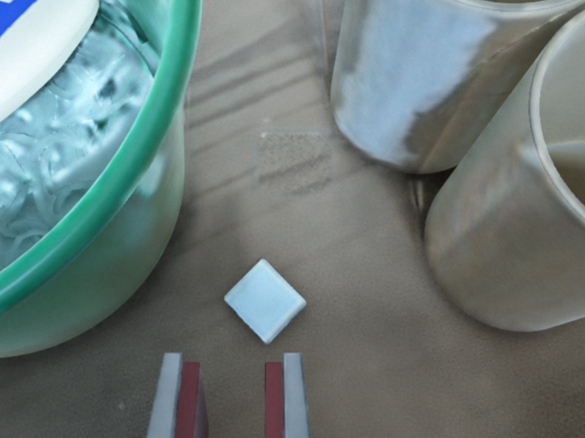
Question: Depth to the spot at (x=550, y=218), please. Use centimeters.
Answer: The camera is 13.4 centimeters from the spot at (x=550, y=218).

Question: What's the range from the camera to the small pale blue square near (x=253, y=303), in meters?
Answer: It's 0.211 meters away.

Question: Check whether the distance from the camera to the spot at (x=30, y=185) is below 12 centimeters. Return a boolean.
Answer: false

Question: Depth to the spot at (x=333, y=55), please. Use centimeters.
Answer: The spot at (x=333, y=55) sits about 24.3 centimeters away.

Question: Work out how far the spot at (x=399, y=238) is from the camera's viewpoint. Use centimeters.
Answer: Approximately 22.3 centimeters.

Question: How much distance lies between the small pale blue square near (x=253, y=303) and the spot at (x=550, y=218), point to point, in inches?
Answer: Just about 4.1 inches.

